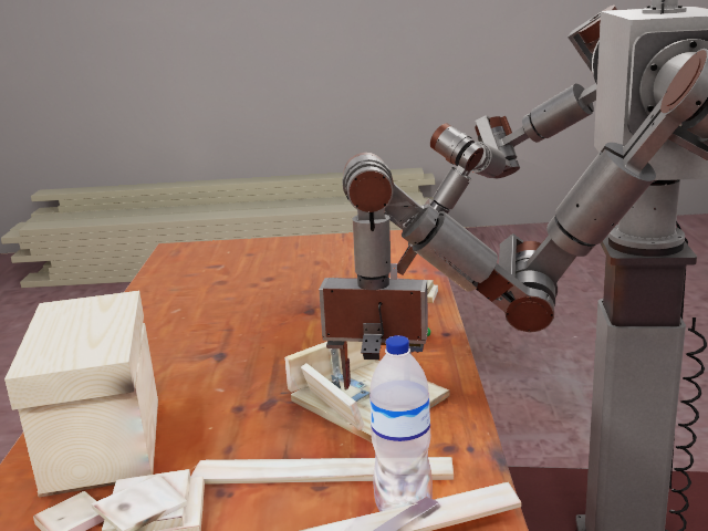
Which object, the clear plastic bottle located at column 391, row 430 or the long pine strip located at column 311, row 469, has more distance to the camera?
=> long pine strip
Estimate the clear plastic bottle located at column 391, row 430's real width, not how big it looks in the image. Measure in inches. Leave out the unit.
=> 3.1
Find the depth of the large wooden box located at column 97, row 436. Measure in inches. Leave out the unit.
=> 45.1
How far away from the viewer does the flat purple-grey strip located at column 419, row 506 sit? Measure in inches. Leave out the unit.
=> 40.6
